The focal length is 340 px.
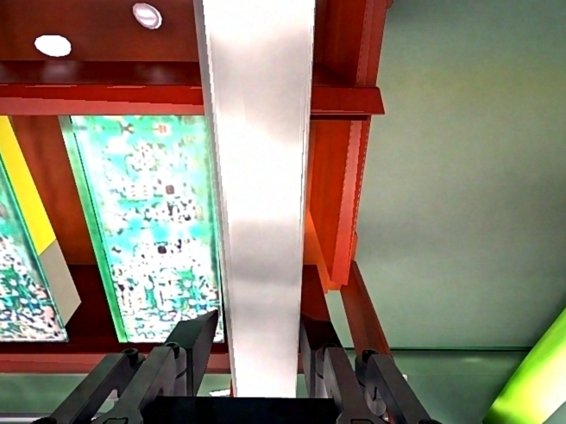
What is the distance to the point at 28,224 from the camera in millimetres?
200

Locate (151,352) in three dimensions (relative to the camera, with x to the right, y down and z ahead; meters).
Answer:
(-0.040, 0.042, 0.101)

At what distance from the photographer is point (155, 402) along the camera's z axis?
3.43 inches

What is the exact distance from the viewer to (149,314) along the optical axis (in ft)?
0.744

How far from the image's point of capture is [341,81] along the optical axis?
0.180m

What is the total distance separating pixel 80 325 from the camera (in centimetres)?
26.2

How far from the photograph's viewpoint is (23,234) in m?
0.194

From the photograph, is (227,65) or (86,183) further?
(86,183)

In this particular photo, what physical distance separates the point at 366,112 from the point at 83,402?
0.497ft

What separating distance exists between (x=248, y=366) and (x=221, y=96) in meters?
0.122

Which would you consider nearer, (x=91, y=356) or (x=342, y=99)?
(x=342, y=99)

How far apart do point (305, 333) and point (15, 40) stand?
294mm

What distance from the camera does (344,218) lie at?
7.99 inches

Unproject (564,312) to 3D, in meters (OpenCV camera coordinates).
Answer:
(0.330, 0.118, 0.413)

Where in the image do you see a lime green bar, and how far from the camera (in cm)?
(543, 369), 42.6 cm

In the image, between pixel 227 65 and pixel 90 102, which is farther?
pixel 90 102

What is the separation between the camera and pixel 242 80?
103 millimetres
